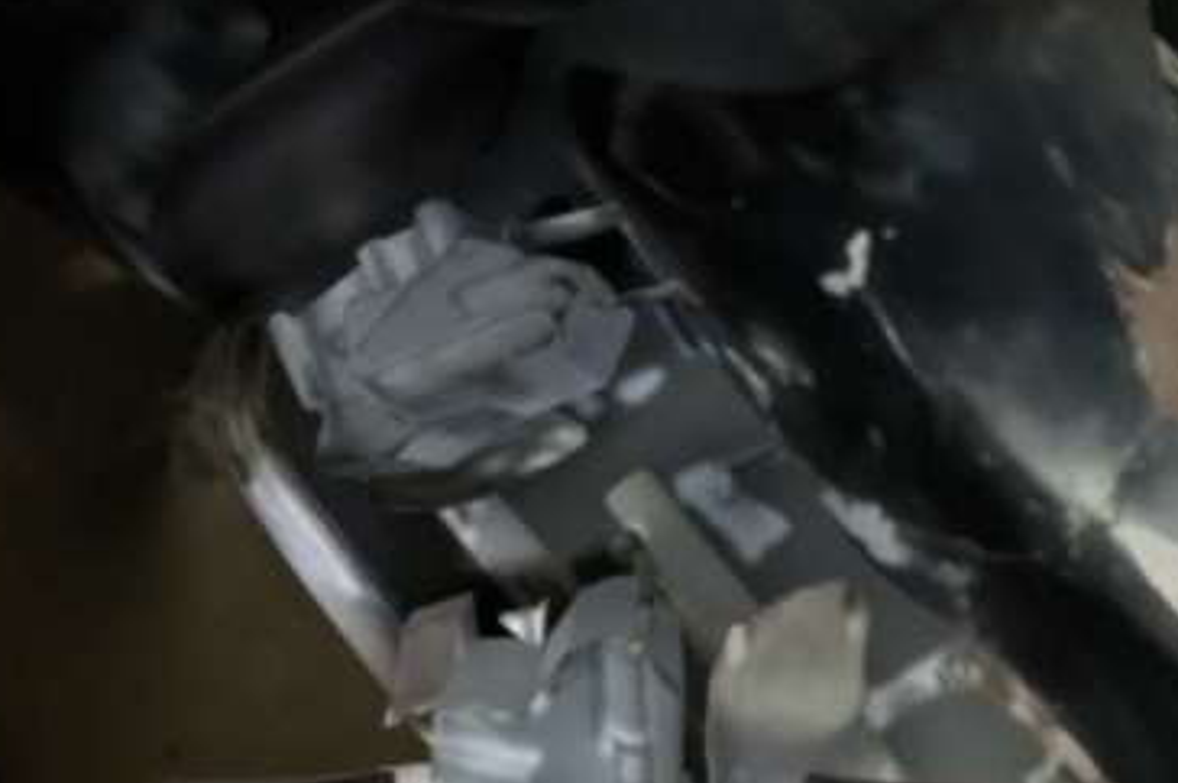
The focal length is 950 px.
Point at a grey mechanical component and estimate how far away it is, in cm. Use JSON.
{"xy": [419, 357], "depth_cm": 22.4}
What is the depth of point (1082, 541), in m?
0.240
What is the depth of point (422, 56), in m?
0.214
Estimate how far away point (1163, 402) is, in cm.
24.5
